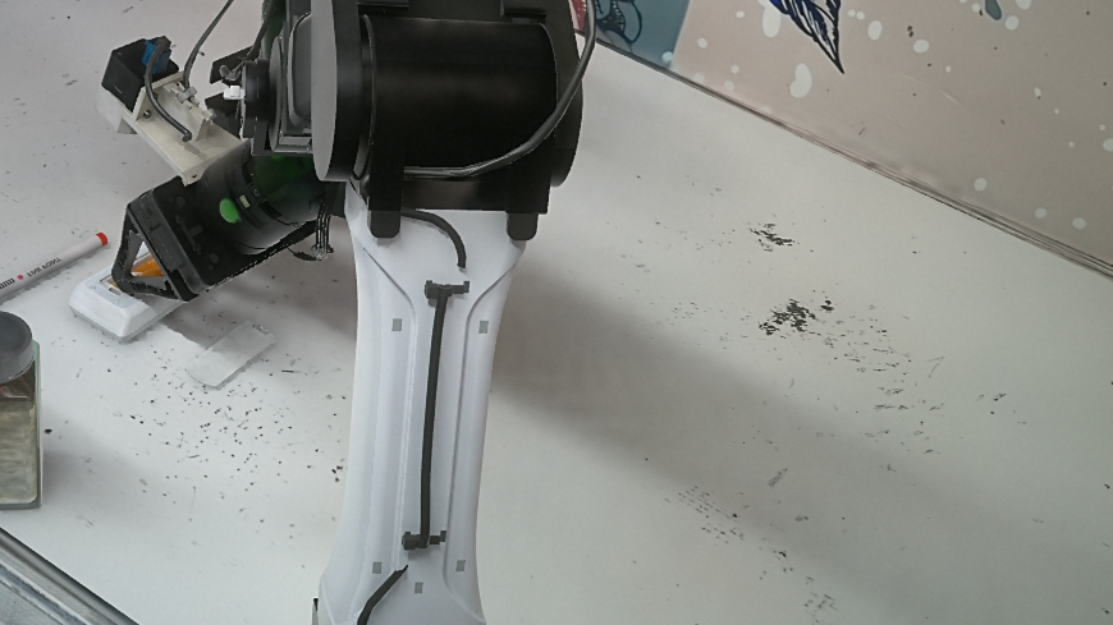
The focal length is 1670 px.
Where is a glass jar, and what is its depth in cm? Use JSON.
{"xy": [4, 450], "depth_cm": 88.4}
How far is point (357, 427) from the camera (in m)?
0.66
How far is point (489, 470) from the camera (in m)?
0.99
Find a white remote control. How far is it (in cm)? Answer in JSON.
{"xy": [120, 313], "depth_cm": 102.1}
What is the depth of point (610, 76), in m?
1.36
